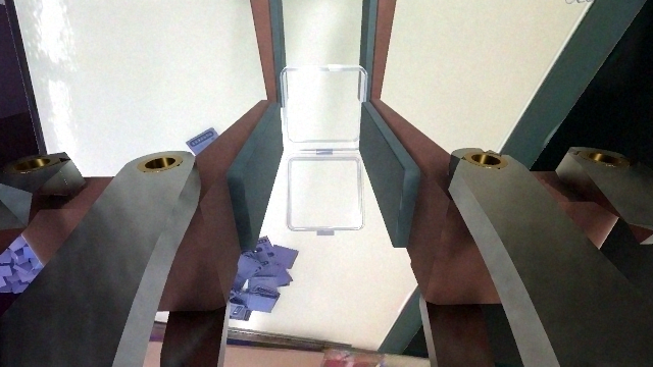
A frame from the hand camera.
Question: i need the depth for the clear plastic box at 307,111
[cm] A rough figure will do. Leave out the unit.
Answer: 13

Question: Compared with the spot at 600,49, is the card at 255,303 farther from the camera? True or false?
Answer: true

Question: Check whether the distance from the camera to the spot at 567,104 is below 60 cm. True or false?
Answer: true

Question: What's the range from the camera to the spot at 382,266 (cm)? A rough figure will do. Leave out the unit.
Answer: 35

Question: I want to know how far the spot at 519,27 is from the camera. [cm] A rough figure will do. Leave out the unit.
Answer: 23

Question: Which is the far one, the spot at 2,15 or the spot at 395,89?
Answer: spot at 2,15

Question: depth from camera for the spot at 182,118
[cm] A rough figure will do. Leave out the unit.
Answer: 25

Question: I want to know how far the card at 255,303 is from the spot at 395,89. [cm] A rough figure will do. Leave out the unit.
Answer: 31

